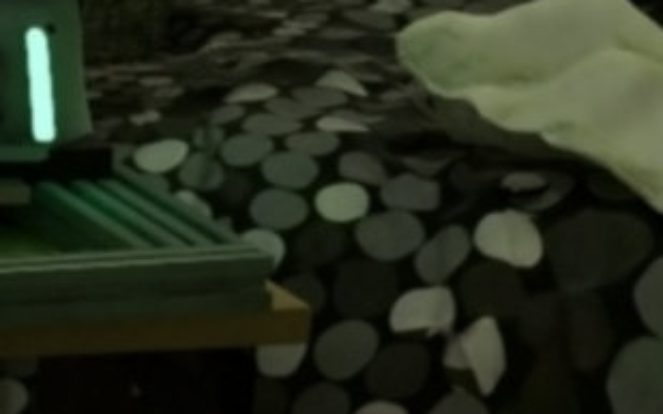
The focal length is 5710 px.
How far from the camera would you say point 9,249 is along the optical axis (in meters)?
3.83

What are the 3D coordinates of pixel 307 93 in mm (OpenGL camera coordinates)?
(-18, 87, -4359)

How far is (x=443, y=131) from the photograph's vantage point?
429.0 centimetres

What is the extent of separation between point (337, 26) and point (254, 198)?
521 millimetres

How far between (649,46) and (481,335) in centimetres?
28.0

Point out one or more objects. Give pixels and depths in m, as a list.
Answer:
- white cloth (653, 106): 4.140 m

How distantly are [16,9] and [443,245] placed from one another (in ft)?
1.42

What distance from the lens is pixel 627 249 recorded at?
4.09 m

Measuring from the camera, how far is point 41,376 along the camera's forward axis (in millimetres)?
4004

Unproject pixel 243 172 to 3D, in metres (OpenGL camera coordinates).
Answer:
(-0.065, 0.025, -4.219)

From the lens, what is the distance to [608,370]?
13.203 feet

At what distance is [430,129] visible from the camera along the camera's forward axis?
14.088ft

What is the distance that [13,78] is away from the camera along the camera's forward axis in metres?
3.85

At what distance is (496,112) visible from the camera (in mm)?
4184
